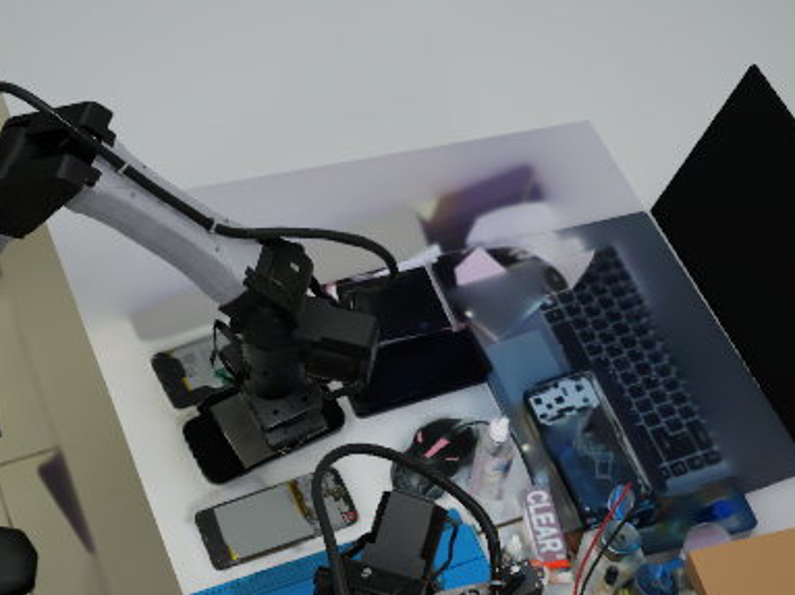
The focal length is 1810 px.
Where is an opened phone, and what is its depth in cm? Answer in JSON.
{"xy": [250, 540], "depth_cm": 180.4}
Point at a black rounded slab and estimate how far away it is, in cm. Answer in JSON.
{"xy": [210, 463], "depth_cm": 185.3}
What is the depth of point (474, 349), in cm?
195.6
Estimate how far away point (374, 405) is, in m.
1.905
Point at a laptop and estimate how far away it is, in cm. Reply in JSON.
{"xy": [725, 212], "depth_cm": 198.2}
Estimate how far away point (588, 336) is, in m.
1.976
